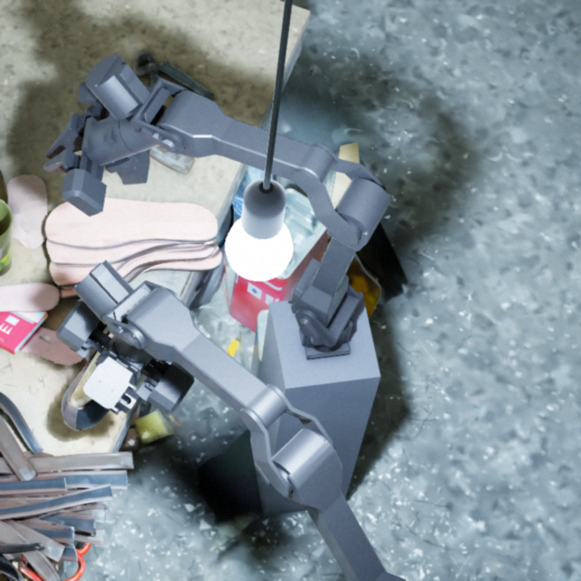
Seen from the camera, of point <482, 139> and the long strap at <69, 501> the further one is point <482, 139>.
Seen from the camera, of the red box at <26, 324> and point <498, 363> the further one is point <498, 363>.
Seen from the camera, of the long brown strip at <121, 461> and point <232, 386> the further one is the long brown strip at <121, 461>.
